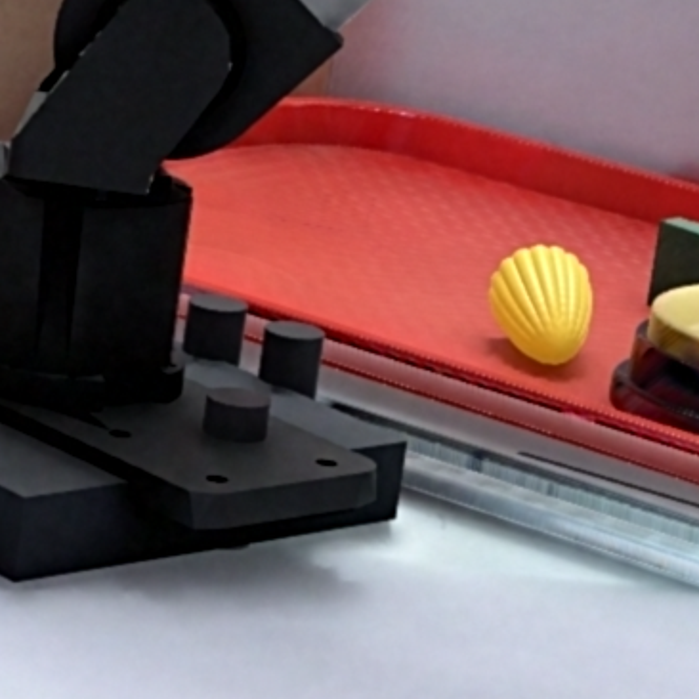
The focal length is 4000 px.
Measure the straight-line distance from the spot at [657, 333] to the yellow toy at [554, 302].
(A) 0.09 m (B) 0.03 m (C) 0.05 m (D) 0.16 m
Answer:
(C) 0.05 m
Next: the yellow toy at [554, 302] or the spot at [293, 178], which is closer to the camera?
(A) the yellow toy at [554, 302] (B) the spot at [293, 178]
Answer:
(A) the yellow toy at [554, 302]
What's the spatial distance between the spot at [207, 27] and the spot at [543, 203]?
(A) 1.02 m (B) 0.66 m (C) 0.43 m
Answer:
(C) 0.43 m
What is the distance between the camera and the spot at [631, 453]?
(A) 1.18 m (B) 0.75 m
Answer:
(A) 1.18 m
